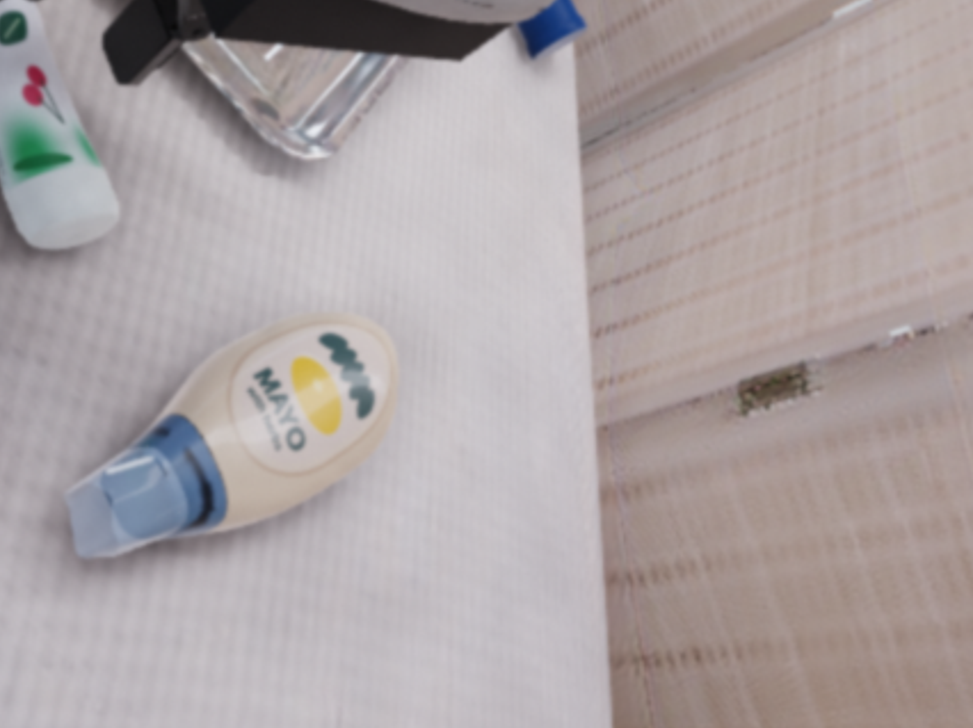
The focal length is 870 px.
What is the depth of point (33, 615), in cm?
29.5
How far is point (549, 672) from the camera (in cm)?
47.2
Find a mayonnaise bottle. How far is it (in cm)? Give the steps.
Location: (220, 455)
Edge pixels: (71, 520), (397, 357)
Size in the image = √((397 − 71)² + (520 − 357)²) = 364 px
Actual size ≈ 14.2 cm
Distance = focal length × actual size ÷ size in the image = 870 × 14.2 ÷ 364 = 33.9 cm
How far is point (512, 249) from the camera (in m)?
0.57
